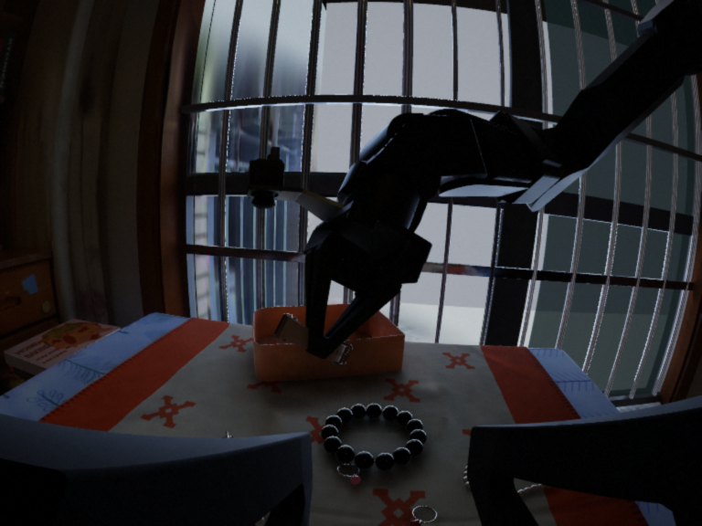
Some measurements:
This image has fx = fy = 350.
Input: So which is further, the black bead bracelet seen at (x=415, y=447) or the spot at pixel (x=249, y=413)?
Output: The spot at pixel (x=249, y=413)
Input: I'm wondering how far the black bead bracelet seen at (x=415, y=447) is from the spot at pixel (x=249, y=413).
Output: Roughly 16.3 cm
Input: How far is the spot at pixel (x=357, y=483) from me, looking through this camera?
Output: Roughly 23.0 cm
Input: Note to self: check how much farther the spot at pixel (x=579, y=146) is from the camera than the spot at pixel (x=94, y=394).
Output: Roughly 14.1 cm
